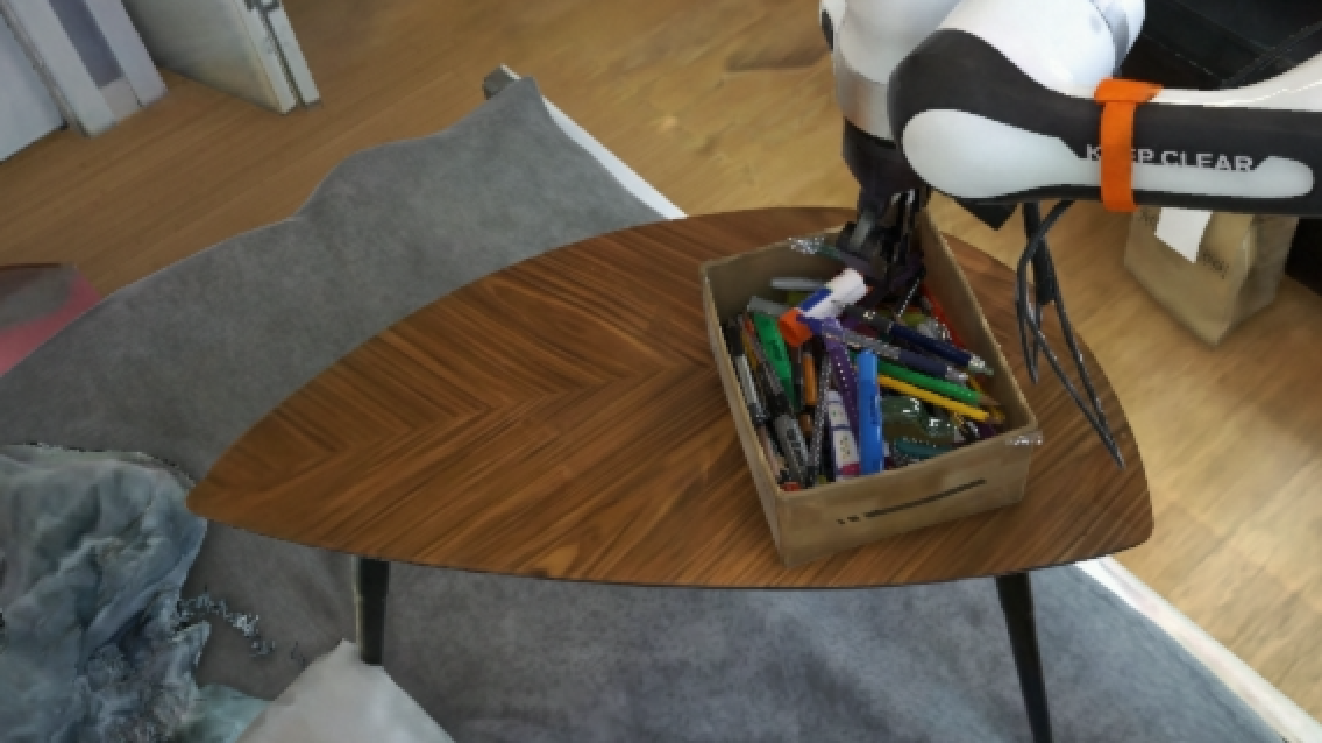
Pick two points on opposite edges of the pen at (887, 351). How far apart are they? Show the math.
Real span ≈ 13.9 cm
Edge pixels: (796, 319), (966, 379)
Span in pixels = √((966 - 796)² + (379 - 319)²) = 180 px
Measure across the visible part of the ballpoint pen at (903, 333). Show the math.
Real span ≈ 14.0 cm
Edge pixels: (831, 303), (995, 372)
Span in pixels = √((995 - 831)² + (372 - 303)²) = 178 px
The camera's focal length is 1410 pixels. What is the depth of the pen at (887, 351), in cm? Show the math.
Depth = focal length × real span / span in pixels = 1410 × 13.9 / 180 = 108.9 cm
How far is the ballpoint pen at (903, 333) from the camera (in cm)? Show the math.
Depth = focal length × real span / span in pixels = 1410 × 14.0 / 178 = 110.9 cm
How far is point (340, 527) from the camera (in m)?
1.117
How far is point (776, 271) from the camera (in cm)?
116.5
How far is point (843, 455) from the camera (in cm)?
107.6
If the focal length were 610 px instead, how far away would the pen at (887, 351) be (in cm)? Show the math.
Depth = focal length × real span / span in pixels = 610 × 13.9 / 180 = 47.1 cm
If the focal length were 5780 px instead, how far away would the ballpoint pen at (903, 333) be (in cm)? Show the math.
Depth = focal length × real span / span in pixels = 5780 × 14.0 / 178 = 454.6 cm
